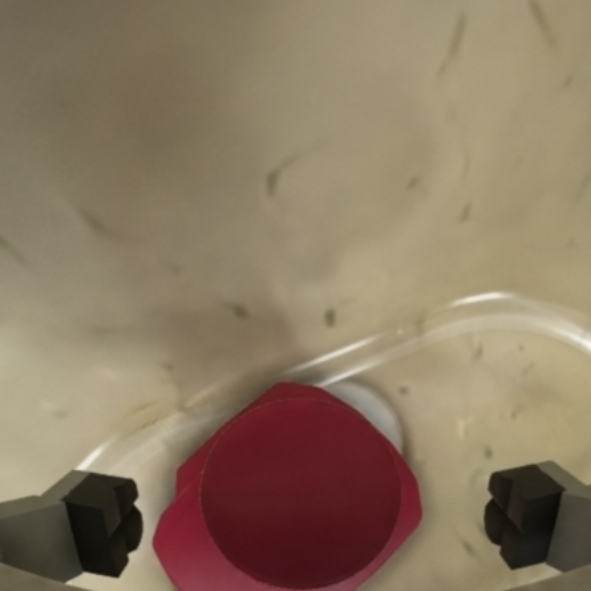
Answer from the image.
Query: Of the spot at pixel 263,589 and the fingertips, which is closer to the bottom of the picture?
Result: The spot at pixel 263,589
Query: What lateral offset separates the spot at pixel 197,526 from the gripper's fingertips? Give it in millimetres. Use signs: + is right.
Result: -49
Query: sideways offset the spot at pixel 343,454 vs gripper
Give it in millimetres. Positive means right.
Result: 7
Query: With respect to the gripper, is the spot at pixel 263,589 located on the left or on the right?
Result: left
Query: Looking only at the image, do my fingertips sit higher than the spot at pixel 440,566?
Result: Yes
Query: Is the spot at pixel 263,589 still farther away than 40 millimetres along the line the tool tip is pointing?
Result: Yes
